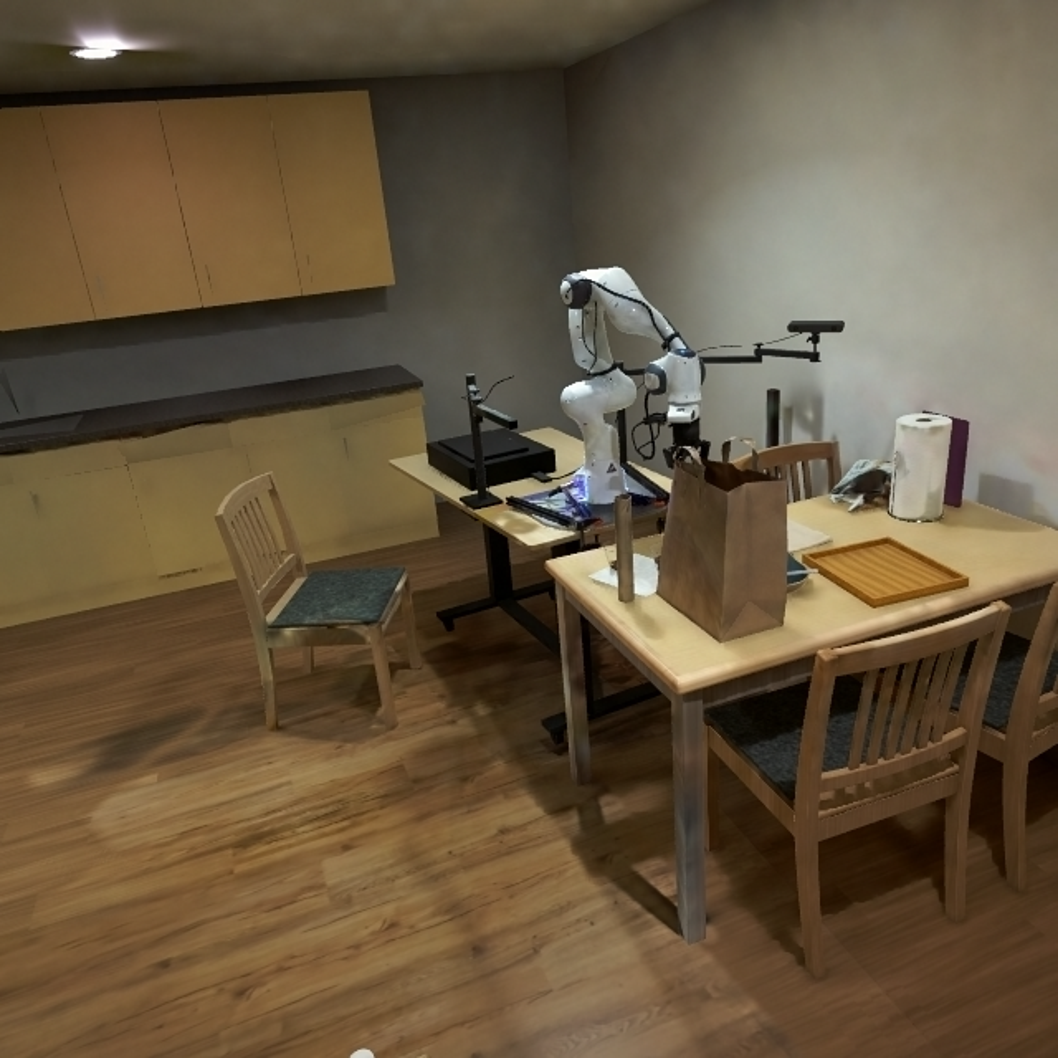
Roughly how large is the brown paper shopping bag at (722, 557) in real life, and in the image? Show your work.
Physical size ≈ 48.5 cm
Edges: (719, 643), (727, 439)
Size in pixels = √((727 - 719)² + (643 - 439)²) = 204 px
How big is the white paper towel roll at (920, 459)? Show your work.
Physical size ≈ 31.3 cm
Edges: (915, 520), (925, 413)
Size in pixels = √((925 - 915)² + (520 - 413)²) = 107 px
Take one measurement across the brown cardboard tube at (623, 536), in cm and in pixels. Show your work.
Physical size ≈ 28.0 cm
Edges: (622, 494), (626, 603)
Size in pixels = √((626 - 622)² + (603 - 494)²) = 109 px
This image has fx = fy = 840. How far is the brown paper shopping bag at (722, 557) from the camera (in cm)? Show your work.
Distance from the camera = focal length · physical size / size in pixels = 840 · 48.5 / 204 = 199.7 cm
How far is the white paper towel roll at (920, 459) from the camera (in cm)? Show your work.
Distance from the camera = focal length · physical size / size in pixels = 840 · 31.3 / 107 = 245.7 cm
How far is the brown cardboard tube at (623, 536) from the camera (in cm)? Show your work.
Distance from the camera = focal length · physical size / size in pixels = 840 · 28.0 / 109 = 215.8 cm
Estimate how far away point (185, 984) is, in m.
2.10
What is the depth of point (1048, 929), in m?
2.02
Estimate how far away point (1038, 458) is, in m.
2.40
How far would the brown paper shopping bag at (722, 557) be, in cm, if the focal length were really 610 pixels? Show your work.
Distance from the camera = focal length · physical size / size in pixels = 610 · 48.5 / 204 = 145.0 cm
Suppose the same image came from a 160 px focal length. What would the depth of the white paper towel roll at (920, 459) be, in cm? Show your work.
Distance from the camera = focal length · physical size / size in pixels = 160 · 31.3 / 107 = 46.8 cm
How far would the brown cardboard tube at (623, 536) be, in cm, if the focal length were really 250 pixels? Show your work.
Distance from the camera = focal length · physical size / size in pixels = 250 · 28.0 / 109 = 64.2 cm
